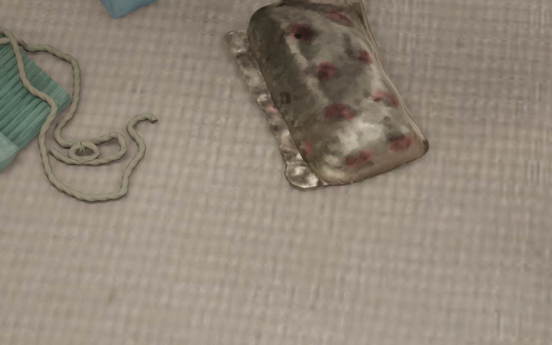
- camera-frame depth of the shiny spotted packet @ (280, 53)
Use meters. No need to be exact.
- about 1.06 metres
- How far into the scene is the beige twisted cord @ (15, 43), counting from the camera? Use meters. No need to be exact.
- about 1.08 metres
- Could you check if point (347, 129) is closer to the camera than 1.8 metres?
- yep
